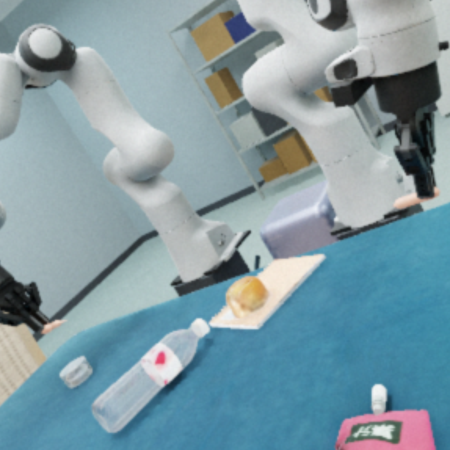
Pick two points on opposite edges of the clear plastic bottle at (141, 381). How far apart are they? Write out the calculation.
True size ≈ 21.4 cm
Edges: (100, 423), (197, 328)
Size in the image = √((197 − 100)² + (423 − 328)²) = 136 px
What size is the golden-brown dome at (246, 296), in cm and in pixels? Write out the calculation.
True size ≈ 7.5 cm
Edges: (232, 311), (261, 282)
Size in the image = √((261 − 232)² + (311 − 282)²) = 41 px
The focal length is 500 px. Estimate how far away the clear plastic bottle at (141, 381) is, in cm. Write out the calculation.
Distance from the camera = focal length × true size ÷ size in the image = 500 × 21.4 ÷ 136 = 78.7 cm
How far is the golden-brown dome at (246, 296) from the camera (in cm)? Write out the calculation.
Distance from the camera = focal length × true size ÷ size in the image = 500 × 7.5 ÷ 41 = 91.5 cm
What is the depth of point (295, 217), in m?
1.24
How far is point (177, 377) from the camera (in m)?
0.85
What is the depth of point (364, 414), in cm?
54.2
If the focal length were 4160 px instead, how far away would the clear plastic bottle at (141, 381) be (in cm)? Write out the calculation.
Distance from the camera = focal length × true size ÷ size in the image = 4160 × 21.4 ÷ 136 = 654.6 cm
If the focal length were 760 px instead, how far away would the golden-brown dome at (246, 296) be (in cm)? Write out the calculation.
Distance from the camera = focal length × true size ÷ size in the image = 760 × 7.5 ÷ 41 = 139.0 cm
